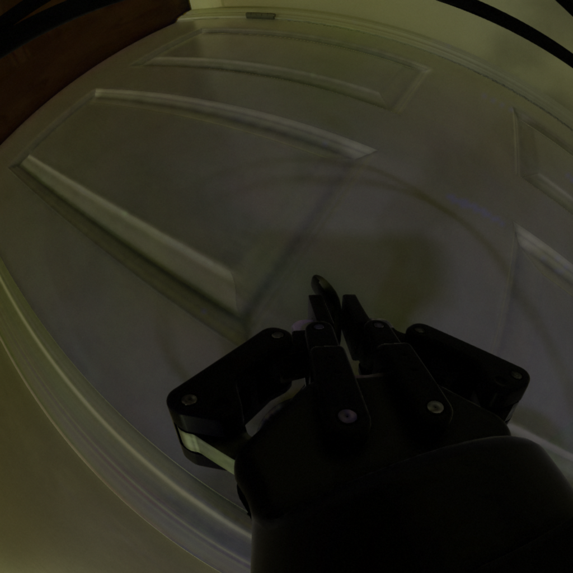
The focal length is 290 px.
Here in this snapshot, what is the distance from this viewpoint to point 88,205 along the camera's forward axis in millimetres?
285

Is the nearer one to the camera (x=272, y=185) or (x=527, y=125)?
(x=272, y=185)

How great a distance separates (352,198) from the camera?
262mm

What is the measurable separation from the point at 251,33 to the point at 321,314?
2.372 ft

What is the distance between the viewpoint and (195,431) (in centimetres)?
7.6

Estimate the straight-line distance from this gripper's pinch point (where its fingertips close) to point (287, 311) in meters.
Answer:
0.055

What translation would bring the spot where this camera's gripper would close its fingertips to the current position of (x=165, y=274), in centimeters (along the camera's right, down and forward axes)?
(-13.4, -2.5, 7.8)

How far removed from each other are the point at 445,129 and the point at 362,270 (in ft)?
0.867

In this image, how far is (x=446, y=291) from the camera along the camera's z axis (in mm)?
220

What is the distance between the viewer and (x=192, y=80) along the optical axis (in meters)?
0.387

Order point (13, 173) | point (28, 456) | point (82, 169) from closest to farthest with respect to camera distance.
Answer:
1. point (28, 456)
2. point (82, 169)
3. point (13, 173)

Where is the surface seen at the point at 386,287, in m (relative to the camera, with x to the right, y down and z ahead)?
(0.079, 0.001, 0.224)

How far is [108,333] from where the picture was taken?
0.216m

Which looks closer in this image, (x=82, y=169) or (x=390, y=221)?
(x=390, y=221)

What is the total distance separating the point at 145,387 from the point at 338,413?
0.595ft

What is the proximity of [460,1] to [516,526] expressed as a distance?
9.6 centimetres

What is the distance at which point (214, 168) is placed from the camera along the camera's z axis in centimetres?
28.6

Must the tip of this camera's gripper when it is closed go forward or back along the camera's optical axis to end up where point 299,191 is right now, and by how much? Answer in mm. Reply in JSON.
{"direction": "forward", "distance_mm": 100}

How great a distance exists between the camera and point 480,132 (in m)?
0.318

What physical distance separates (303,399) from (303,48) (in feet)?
1.961

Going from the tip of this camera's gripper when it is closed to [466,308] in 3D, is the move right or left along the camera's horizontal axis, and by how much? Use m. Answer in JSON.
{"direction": "right", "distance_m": 0.125}

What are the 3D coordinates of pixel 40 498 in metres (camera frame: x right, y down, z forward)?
(-0.268, 0.230, 0.177)

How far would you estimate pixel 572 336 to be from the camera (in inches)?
7.63

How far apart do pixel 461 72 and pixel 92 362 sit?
2.470 feet

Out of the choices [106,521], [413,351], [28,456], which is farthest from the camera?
[28,456]

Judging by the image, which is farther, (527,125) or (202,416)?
(527,125)

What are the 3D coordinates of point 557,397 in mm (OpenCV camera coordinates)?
(247, 101, 173)
